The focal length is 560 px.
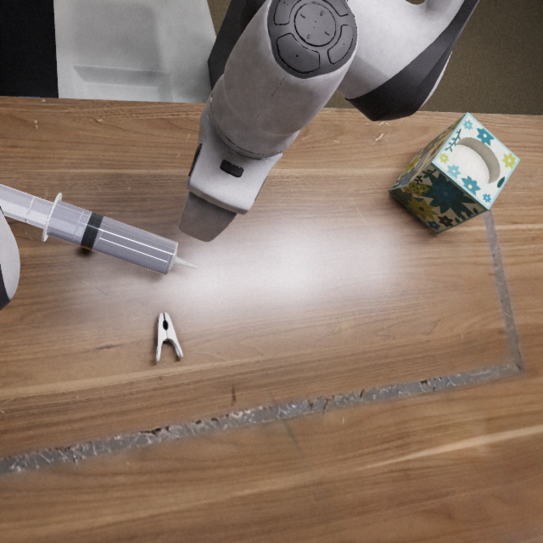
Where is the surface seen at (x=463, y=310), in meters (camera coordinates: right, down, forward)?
(0.314, 0.064, 0.916)

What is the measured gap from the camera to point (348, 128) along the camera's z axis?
917mm

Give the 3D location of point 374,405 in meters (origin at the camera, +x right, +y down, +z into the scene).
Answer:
(0.152, 0.198, 0.829)

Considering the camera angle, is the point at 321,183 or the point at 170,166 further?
the point at 321,183

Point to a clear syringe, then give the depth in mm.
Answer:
(11,200), 691 mm

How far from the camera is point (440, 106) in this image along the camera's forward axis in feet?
6.925

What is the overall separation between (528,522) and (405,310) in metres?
0.379

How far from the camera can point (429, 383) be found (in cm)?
86.8

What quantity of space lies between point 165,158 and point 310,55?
0.442m

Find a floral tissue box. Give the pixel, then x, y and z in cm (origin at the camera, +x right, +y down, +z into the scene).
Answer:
[462, 156], at (28.8, -17.3, 84.5)

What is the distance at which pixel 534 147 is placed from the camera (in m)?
1.044

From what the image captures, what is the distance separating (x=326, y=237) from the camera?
0.861 meters

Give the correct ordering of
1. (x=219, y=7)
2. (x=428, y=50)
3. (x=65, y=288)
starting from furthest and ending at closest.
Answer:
(x=219, y=7) → (x=65, y=288) → (x=428, y=50)

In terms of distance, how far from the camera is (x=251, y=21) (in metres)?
0.419

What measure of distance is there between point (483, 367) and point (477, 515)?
0.223 metres

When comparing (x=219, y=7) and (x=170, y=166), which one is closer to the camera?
(x=170, y=166)

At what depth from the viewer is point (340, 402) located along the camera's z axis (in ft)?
2.667

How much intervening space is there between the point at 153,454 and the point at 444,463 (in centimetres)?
43.6

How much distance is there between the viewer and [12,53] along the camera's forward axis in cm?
104.5

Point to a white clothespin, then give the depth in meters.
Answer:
(160, 330), 0.736 meters
